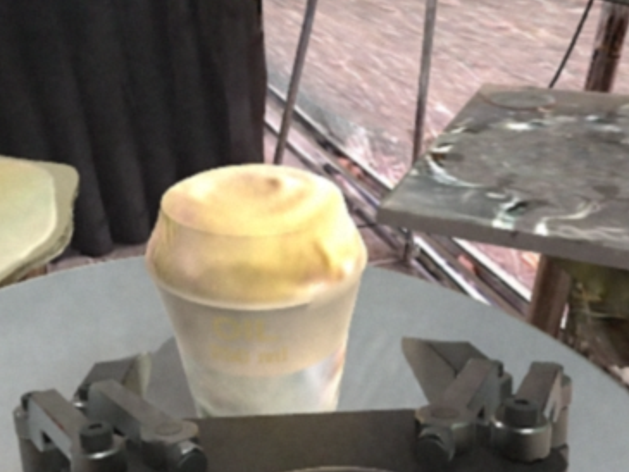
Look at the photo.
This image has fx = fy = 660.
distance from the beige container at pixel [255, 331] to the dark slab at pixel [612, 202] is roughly 34.8 cm
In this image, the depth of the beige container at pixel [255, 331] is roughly 20.7 cm.
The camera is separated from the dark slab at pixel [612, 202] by 47.2 cm.
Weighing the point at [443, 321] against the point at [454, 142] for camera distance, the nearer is the point at [443, 321].
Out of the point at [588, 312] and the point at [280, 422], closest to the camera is the point at [280, 422].
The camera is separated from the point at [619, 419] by 27.1 cm.
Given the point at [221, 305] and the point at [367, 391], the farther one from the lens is the point at [367, 391].
